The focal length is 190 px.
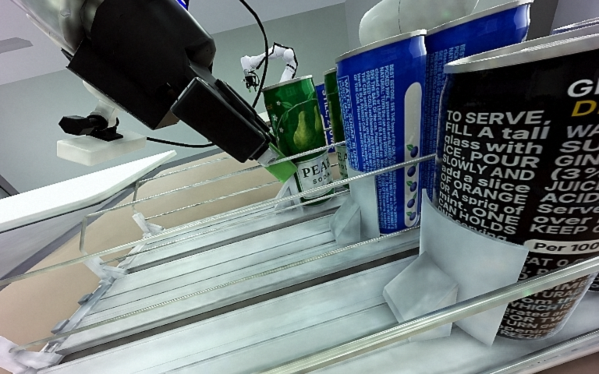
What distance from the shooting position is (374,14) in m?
0.477

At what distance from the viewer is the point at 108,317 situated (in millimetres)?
155

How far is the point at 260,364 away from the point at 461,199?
126 millimetres

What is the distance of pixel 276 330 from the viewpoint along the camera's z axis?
0.115 metres

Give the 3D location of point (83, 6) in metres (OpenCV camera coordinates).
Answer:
(-0.137, -0.115, 0.122)

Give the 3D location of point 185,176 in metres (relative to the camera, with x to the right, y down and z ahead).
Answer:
(-0.320, -0.030, 0.537)

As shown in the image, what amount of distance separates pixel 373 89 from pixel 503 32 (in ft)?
0.208

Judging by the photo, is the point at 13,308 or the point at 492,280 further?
the point at 13,308

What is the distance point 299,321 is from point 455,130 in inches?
4.93

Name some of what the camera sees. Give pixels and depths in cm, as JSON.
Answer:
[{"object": "blue beverage can", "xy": [385, 134], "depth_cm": 11.7}]

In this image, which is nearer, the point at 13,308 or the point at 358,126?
the point at 358,126

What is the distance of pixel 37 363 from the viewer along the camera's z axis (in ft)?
0.425

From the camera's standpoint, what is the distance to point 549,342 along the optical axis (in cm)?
8.4

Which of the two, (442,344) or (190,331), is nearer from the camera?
(442,344)

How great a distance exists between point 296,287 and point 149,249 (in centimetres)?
15.5

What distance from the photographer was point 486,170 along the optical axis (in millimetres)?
61

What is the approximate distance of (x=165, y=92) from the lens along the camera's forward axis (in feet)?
0.500

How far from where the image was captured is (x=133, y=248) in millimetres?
240
